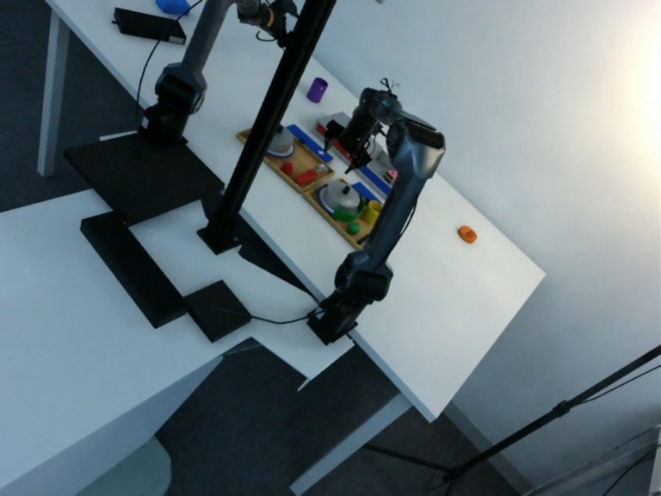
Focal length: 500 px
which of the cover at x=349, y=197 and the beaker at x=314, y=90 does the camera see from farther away The more distant is the beaker.
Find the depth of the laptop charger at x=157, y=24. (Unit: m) Approximately 1.47 meters.
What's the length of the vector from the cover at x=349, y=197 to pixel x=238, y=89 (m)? Approximately 0.51 meters.
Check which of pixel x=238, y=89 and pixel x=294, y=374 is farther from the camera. Pixel x=294, y=374 is more distant.
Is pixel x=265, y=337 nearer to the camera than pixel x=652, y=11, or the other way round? It's pixel x=265, y=337.
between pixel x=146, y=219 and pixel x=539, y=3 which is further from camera I'd go with pixel x=539, y=3.
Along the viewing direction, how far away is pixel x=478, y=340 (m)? It's about 1.24 meters away.
